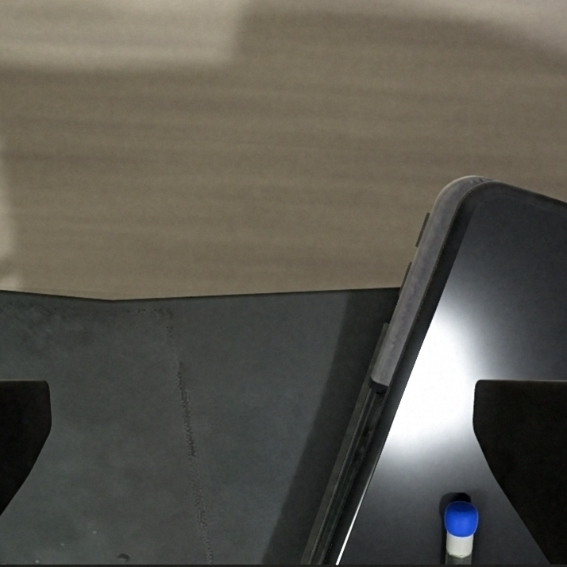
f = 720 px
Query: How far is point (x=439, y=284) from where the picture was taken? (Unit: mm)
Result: 238 mm
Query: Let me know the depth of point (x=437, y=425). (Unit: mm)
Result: 249 mm
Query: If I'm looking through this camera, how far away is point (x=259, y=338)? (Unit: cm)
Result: 29.0 cm
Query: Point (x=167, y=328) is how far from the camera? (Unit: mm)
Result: 289 mm
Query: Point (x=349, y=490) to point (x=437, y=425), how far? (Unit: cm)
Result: 4.3 cm
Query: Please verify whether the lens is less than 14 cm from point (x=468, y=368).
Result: no
